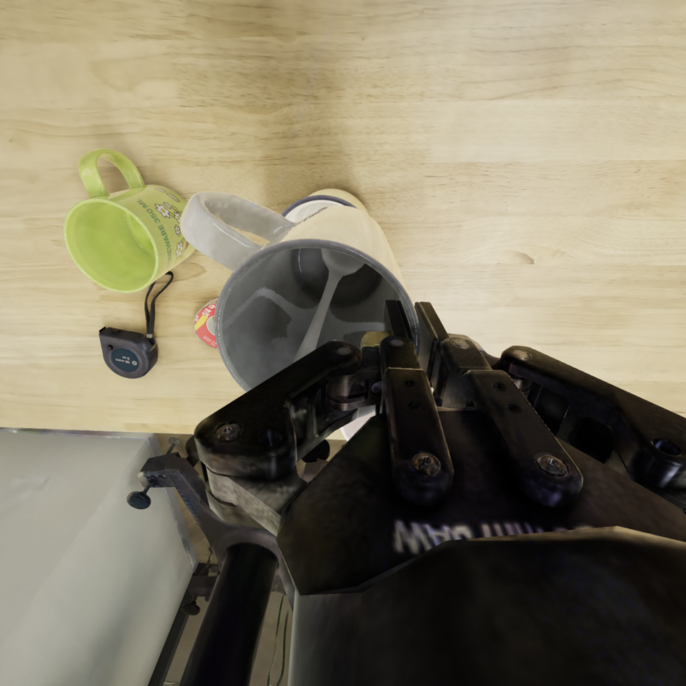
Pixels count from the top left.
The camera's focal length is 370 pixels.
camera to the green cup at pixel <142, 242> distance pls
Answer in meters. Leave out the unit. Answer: 0.417
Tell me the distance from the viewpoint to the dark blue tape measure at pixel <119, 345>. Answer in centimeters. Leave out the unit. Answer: 45.9
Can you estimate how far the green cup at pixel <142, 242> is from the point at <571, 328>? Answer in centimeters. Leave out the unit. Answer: 50.8
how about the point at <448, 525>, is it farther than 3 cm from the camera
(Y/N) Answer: Y
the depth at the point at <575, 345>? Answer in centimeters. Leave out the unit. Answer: 45.3
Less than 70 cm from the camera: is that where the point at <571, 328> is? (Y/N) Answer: Y
